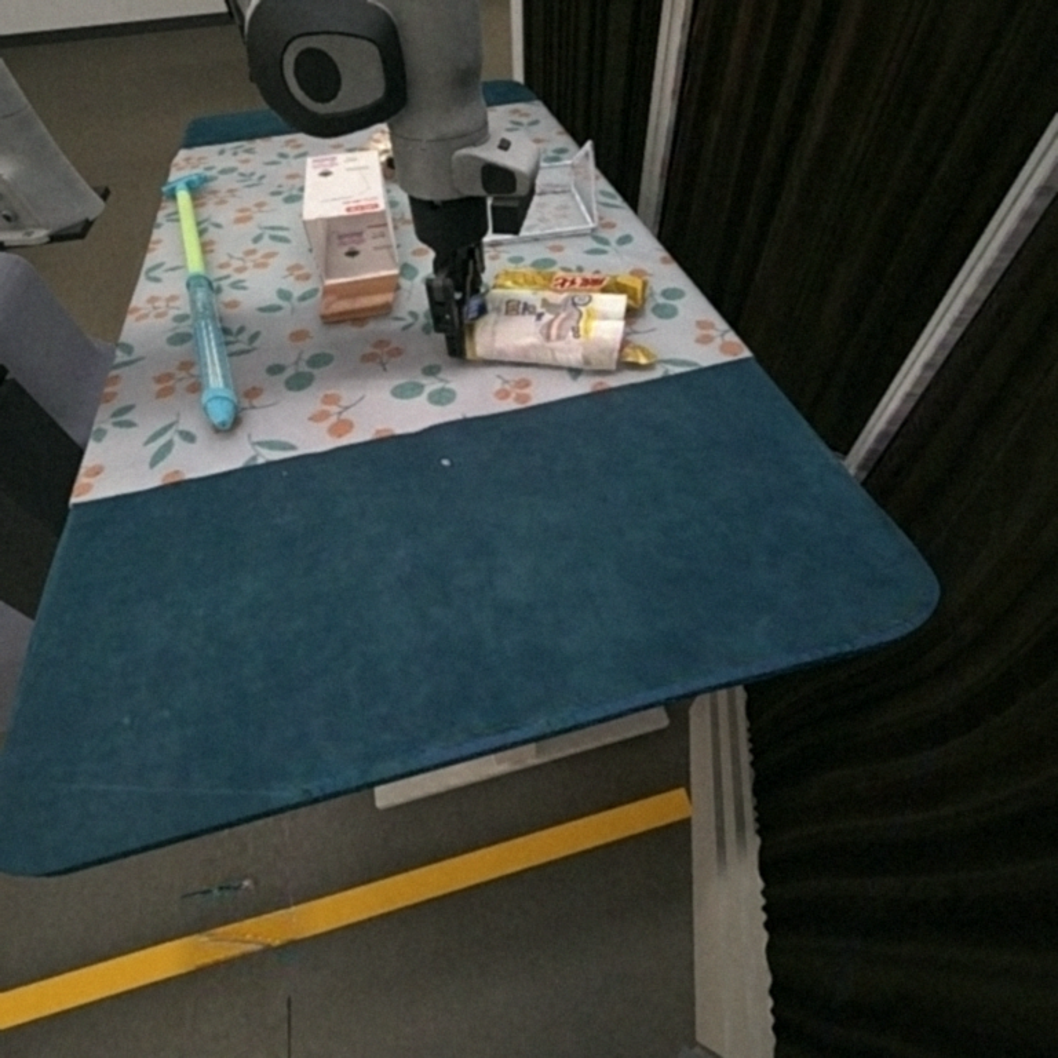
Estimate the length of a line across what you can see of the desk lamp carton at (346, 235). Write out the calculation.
Real size ~ 11.1 cm
Edge pixels: (310, 242), (392, 228)
Apparent size = sqrt((392 - 310)**2 + (242 - 228)**2) = 83 px
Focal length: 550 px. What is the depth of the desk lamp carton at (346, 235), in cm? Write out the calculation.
Depth = focal length * real size / apparent size = 550 * 11.1 / 83 = 73.6 cm
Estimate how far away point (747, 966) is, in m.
0.655
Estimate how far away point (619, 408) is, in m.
0.574
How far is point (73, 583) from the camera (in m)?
0.467
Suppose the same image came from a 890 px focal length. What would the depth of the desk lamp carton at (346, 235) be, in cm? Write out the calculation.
Depth = focal length * real size / apparent size = 890 * 11.1 / 83 = 119.0 cm
